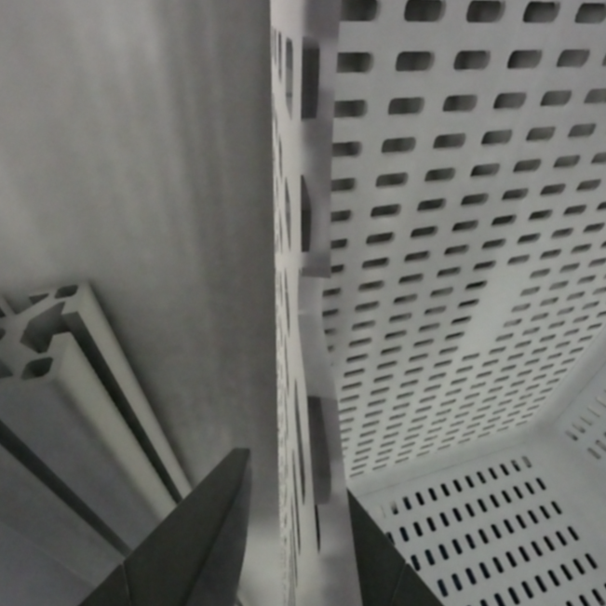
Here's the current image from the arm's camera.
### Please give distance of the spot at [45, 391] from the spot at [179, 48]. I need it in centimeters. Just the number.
8.3

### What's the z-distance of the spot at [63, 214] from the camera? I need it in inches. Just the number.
3.6

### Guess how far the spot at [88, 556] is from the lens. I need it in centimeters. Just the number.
13.1

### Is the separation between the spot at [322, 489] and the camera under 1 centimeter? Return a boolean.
false

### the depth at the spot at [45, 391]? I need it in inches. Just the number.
3.0

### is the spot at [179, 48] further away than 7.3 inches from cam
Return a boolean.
false

